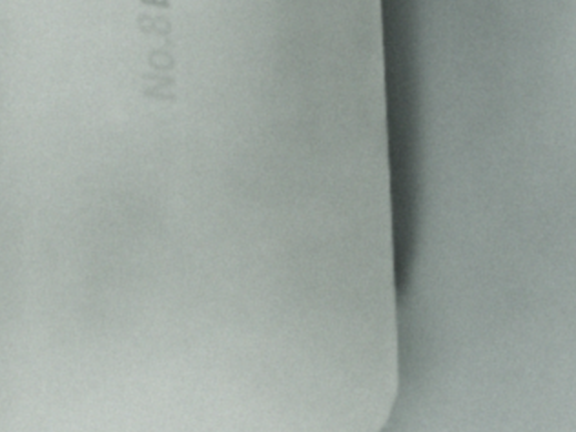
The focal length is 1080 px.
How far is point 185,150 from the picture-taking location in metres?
0.144

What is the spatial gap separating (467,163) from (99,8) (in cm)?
6.4

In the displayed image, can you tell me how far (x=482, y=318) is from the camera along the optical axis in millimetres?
175

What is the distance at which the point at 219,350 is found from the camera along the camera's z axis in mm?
150

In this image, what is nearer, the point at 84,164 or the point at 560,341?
the point at 84,164

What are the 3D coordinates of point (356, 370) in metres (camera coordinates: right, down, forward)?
(0.010, 0.022, 0.150)

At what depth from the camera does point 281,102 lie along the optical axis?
14.3 cm

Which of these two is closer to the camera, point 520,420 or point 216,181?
point 216,181

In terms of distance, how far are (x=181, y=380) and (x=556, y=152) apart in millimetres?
70

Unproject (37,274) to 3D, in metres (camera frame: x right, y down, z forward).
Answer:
(-0.034, 0.008, 0.149)

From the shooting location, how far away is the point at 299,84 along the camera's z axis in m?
0.143

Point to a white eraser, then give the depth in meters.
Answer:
(137, 288), 0.148 meters

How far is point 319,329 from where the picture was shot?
0.149m

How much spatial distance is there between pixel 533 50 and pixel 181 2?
6.0 cm

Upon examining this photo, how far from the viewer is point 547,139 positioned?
0.172 m

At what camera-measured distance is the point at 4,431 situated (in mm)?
155

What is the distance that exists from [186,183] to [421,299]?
5.0 centimetres
